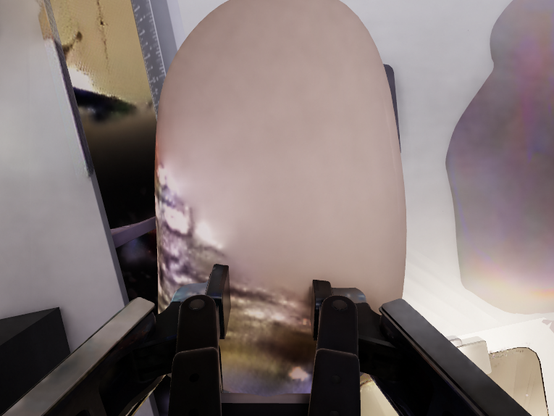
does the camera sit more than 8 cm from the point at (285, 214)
Yes.
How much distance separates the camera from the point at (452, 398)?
8.9 cm.
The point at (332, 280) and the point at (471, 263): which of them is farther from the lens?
The point at (471, 263).
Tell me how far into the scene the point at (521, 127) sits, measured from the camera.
27.4 cm.
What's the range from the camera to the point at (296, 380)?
16.9 cm.
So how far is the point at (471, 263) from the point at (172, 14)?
32.5 cm.
